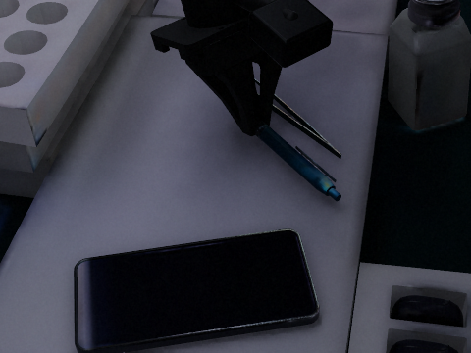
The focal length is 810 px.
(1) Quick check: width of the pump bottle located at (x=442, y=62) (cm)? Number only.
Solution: 7.3
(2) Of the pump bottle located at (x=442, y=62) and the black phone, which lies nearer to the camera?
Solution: black phone
